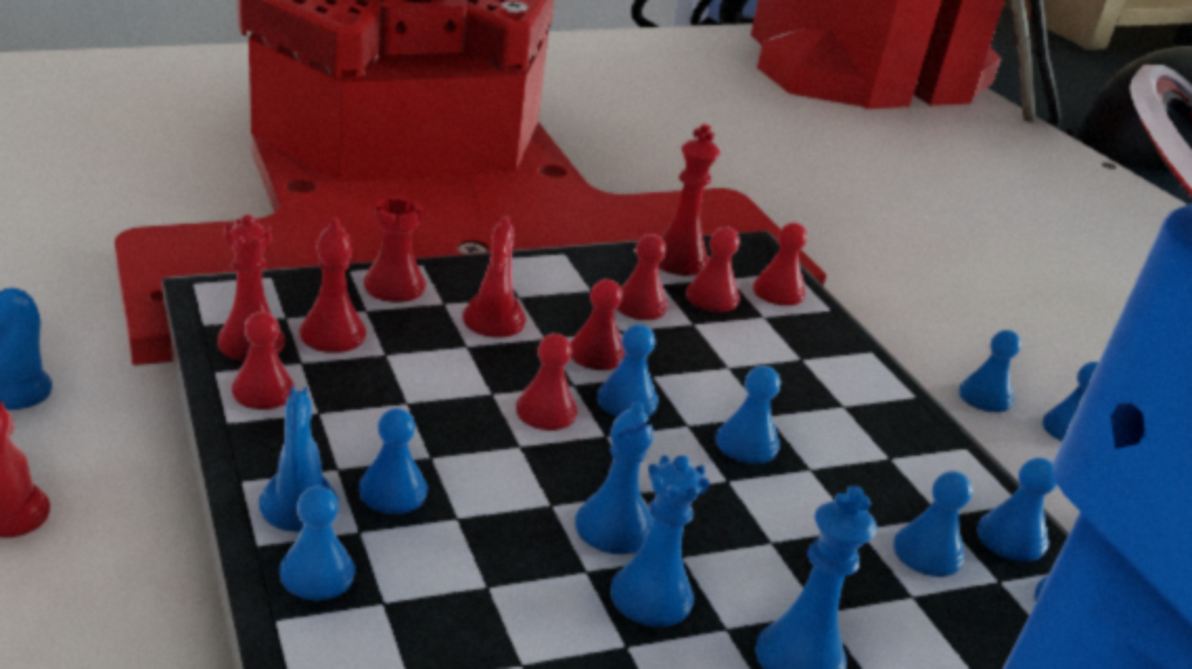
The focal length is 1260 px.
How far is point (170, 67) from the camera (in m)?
0.509
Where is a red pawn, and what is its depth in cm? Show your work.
Location: (776, 289)
Endpoints: (778, 304), (781, 230)
Size in pixels = sqrt((781 - 778)**2 + (304 - 230)**2) = 74 px
Real size ~ 2.1 cm
Distance = focal length * real size / size in pixels = 1260 * 2.1 / 74 = 35.8 cm
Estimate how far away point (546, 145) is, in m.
0.454
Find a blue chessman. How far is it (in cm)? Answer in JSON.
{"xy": [655, 605], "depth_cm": 25.0}
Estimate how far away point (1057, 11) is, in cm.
66.5
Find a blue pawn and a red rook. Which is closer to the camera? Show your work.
Blue pawn: pixel (755, 435), depth ~ 29.5 cm
Red rook: pixel (379, 283), depth ~ 34.2 cm
Comparison: 29.5 < 34.2
Closer: blue pawn
